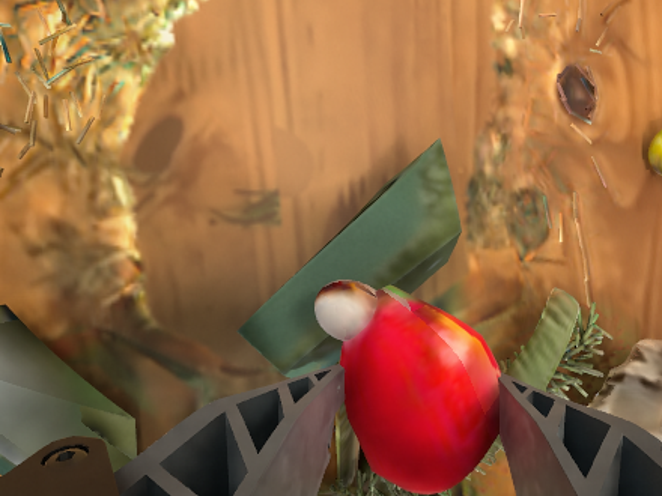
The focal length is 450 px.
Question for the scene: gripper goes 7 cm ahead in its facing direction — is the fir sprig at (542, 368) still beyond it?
No.
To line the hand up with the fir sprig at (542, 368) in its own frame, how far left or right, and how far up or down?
43 mm to the right, 22 mm down.
